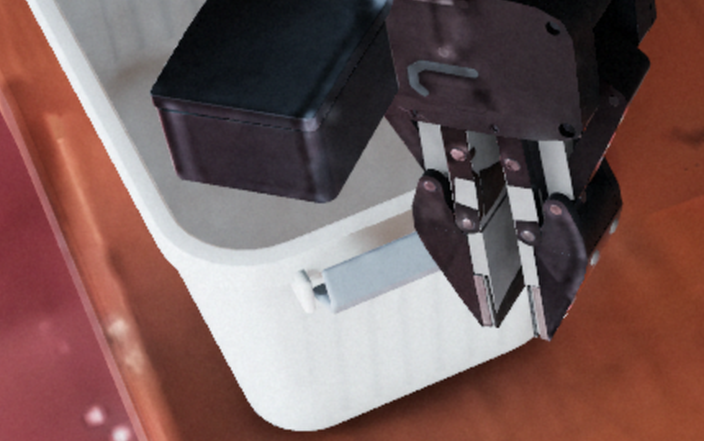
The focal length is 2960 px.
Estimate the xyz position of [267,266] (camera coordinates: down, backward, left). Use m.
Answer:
(0.015, -0.969, 0.028)

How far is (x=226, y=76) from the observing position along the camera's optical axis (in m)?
0.708

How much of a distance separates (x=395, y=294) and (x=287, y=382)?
5.4 centimetres

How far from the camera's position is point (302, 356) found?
3.390 feet

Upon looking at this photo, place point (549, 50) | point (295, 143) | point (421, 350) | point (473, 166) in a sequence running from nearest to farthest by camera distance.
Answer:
point (295, 143)
point (549, 50)
point (473, 166)
point (421, 350)

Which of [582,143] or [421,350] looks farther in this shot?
[421,350]

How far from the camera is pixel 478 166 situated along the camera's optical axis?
0.848 m

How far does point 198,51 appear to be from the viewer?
71.6cm

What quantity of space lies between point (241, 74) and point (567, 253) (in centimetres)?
17.2

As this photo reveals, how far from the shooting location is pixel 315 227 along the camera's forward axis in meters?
1.141

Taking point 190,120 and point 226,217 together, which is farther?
point 226,217

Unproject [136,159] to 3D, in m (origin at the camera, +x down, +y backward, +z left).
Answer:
(-0.021, -1.003, 0.073)

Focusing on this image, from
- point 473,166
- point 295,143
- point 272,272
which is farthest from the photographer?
point 272,272

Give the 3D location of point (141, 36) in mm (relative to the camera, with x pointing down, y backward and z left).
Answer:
(-74, -1193, 85)

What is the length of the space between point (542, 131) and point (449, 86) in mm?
29

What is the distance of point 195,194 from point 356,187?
63 mm

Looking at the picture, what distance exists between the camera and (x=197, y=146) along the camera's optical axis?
2.346 ft

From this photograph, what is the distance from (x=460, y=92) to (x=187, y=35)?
11.1 cm

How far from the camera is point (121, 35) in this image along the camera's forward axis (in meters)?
1.188

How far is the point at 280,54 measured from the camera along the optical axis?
0.709m

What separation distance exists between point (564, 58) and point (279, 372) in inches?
11.43

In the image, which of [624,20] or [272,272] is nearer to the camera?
[624,20]

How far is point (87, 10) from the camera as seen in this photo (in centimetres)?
116.9
